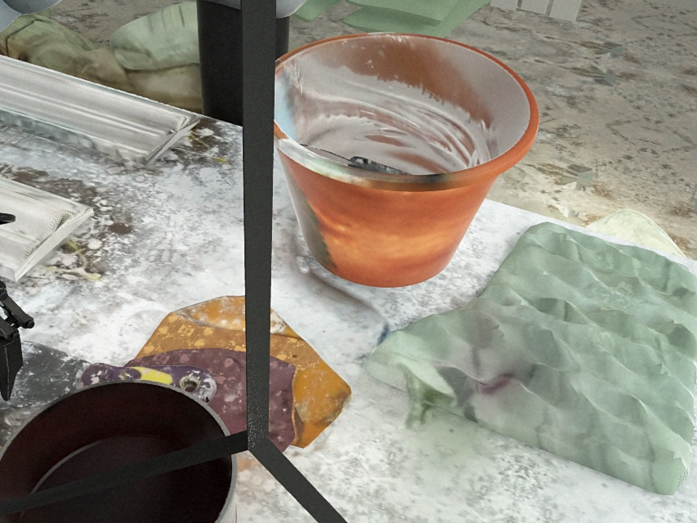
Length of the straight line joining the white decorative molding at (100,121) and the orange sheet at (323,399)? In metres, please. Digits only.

0.497

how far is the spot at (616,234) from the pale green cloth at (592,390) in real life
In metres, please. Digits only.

1.008

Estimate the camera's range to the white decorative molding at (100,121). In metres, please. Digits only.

0.953

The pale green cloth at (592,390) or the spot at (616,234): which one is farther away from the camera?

spot at (616,234)

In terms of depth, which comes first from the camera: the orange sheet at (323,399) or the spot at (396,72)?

orange sheet at (323,399)

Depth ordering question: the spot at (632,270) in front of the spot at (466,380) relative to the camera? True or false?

False.

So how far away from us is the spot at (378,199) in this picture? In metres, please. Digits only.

0.677

